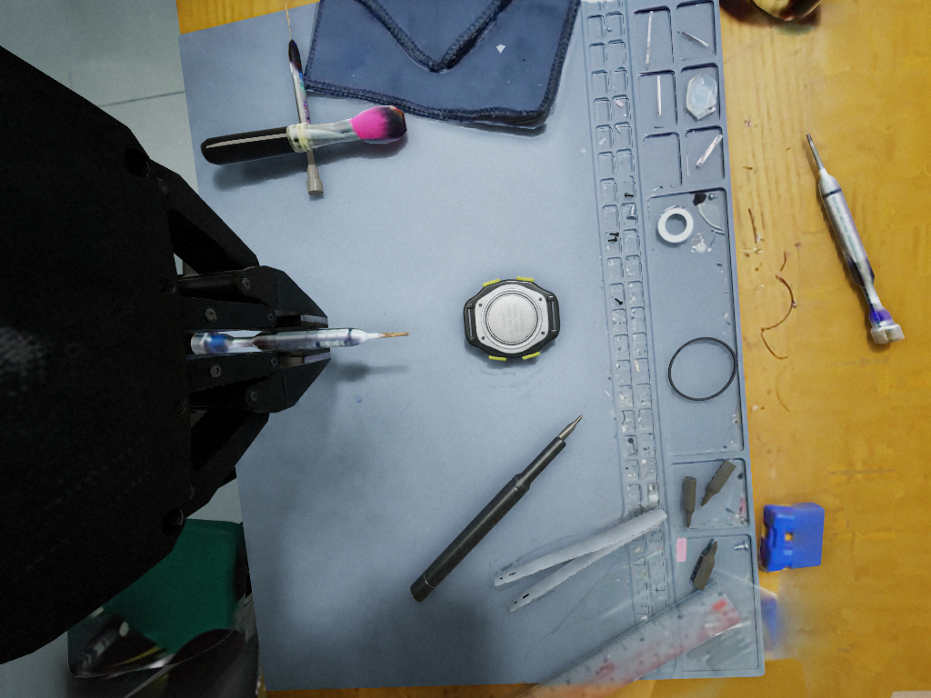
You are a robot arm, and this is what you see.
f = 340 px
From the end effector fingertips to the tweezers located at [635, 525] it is 0.19 meters.
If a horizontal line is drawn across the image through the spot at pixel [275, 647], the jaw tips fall above it.
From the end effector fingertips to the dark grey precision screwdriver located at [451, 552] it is 0.14 meters.
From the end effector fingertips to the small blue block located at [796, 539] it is 0.26 meters.
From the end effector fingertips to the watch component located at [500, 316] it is 0.10 meters.
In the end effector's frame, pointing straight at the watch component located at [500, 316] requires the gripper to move up.
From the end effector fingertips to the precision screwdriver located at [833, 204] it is 0.26 meters.
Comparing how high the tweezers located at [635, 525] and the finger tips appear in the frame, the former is lower.
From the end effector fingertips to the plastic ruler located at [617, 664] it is 0.24 meters.
